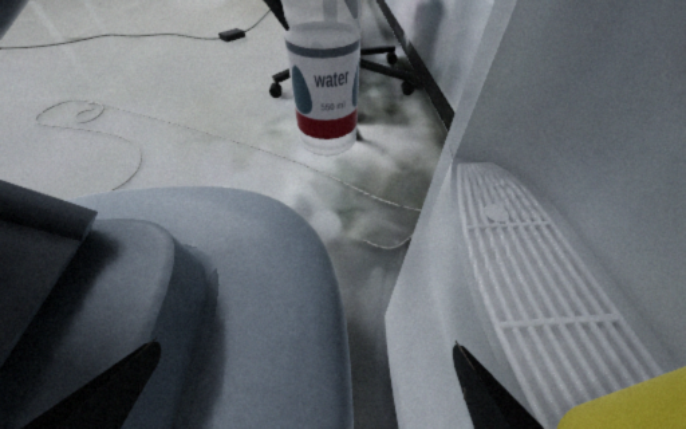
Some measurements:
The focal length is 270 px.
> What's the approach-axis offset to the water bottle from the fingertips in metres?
0.169 metres in the pointing direction.
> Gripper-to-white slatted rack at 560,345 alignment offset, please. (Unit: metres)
Go 0.106 metres to the right and 0.031 metres down.
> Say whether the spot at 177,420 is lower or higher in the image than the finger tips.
The spot at 177,420 is lower in the image.
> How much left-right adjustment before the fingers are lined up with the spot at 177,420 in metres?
Maybe 0.124 metres to the left.
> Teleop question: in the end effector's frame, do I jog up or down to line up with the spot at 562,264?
In the gripper frame, pointing straight at the spot at 562,264 requires the gripper to move down.
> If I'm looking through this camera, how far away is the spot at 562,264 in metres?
I'd say 0.142 metres.
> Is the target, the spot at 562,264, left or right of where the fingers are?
Looks like right.
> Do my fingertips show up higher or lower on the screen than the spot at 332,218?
The fingertips are lower in the image.
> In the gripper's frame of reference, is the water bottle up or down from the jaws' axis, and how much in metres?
I'd say 0.101 metres up.
